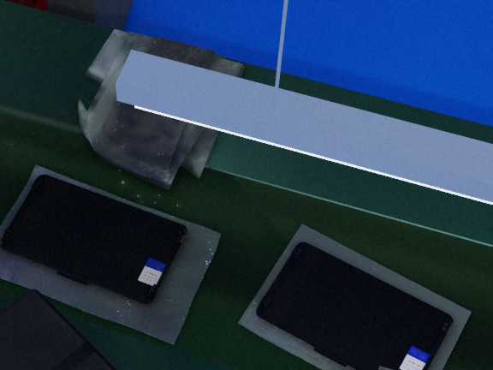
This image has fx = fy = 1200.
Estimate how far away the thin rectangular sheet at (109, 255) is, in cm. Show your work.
True size: about 42.7 cm
Edge pixels: (6, 217), (197, 289)
Size in pixels = sqrt((197 - 6)^2 + (289 - 217)^2) = 204 px
Depth = focal length * true size / size in pixels = 1200 * 42.7 / 204 = 251.2 cm
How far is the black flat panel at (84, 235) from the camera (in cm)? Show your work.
True size: about 34.0 cm
Edge pixels: (17, 211), (169, 267)
Size in pixels = sqrt((169 - 17)^2 + (267 - 211)^2) = 162 px
Depth = focal length * true size / size in pixels = 1200 * 34.0 / 162 = 251.9 cm
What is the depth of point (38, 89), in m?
2.670
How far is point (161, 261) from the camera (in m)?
2.416
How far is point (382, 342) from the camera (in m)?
2.313
